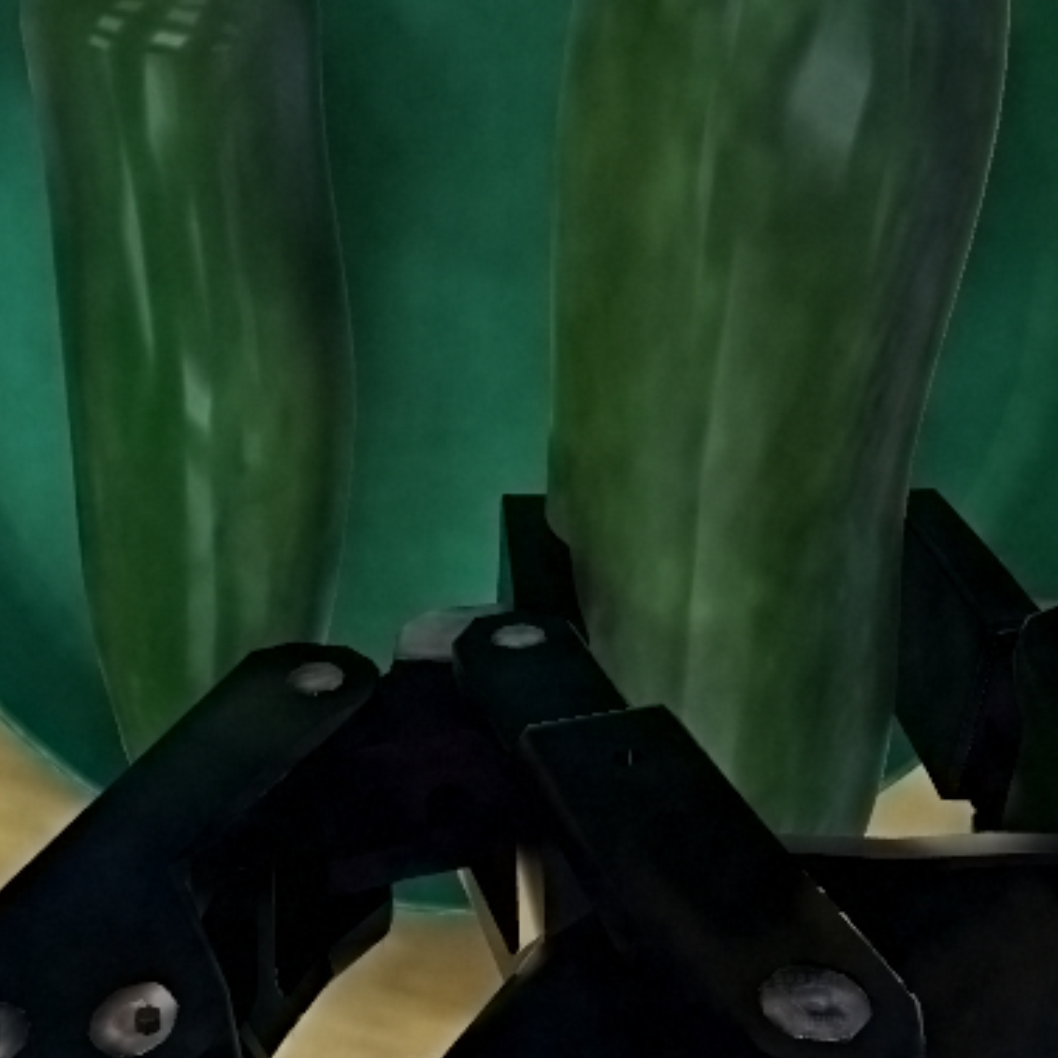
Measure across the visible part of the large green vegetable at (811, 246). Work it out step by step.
True span ≈ 3.9 cm
Opposite edges: (553, 201), (962, 273)
Apparent span = √((962 - 553)² + (273 - 201)²) = 415 px
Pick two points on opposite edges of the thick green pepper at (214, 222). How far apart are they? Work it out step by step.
True span ≈ 3.5 cm
Opposite edges: (53, 257), (333, 198)
Apparent span = √((333 - 53)² + (257 - 198)²) = 286 px
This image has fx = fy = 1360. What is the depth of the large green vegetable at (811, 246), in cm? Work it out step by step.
Depth = focal length · true span / apparent span = 1360 · 3.9 / 415 = 12.8 cm
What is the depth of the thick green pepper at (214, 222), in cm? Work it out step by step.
Depth = focal length · true span / apparent span = 1360 · 3.5 / 286 = 16.6 cm
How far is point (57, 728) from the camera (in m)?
0.219
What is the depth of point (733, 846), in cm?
8.8
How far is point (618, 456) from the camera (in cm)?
13.9
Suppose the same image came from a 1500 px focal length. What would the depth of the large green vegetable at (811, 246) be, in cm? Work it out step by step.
Depth = focal length · true span / apparent span = 1500 · 3.9 / 415 = 14.1 cm
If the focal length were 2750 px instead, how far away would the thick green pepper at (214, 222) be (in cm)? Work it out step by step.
Depth = focal length · true span / apparent span = 2750 · 3.5 / 286 = 33.7 cm
